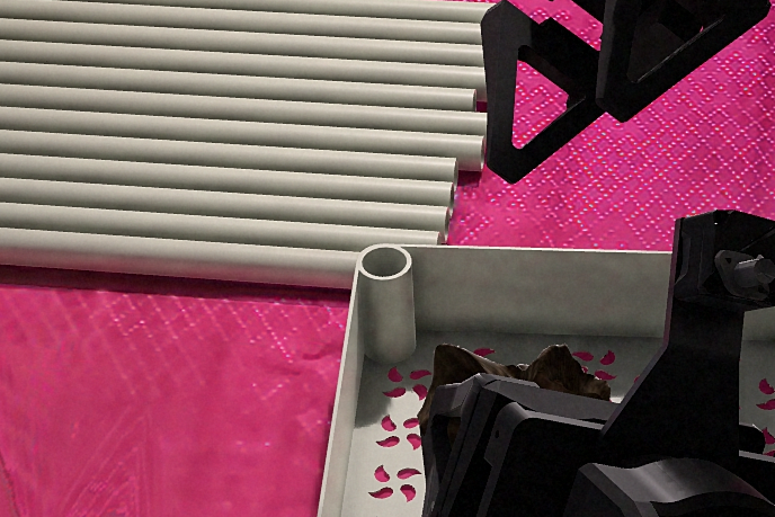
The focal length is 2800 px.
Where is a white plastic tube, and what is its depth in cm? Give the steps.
Pixel: (195, 259)
Edge pixels: (132, 273), (135, 236)
Span in the image = √((135 - 132)² + (273 - 236)²) = 37 px
Physical span ≈ 1.7 cm
Distance from the camera = focal length · physical span / span in the image = 2800 · 1.7 / 37 = 128.6 cm
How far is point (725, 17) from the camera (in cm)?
109.3
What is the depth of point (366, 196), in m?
1.35
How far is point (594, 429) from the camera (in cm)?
82.8
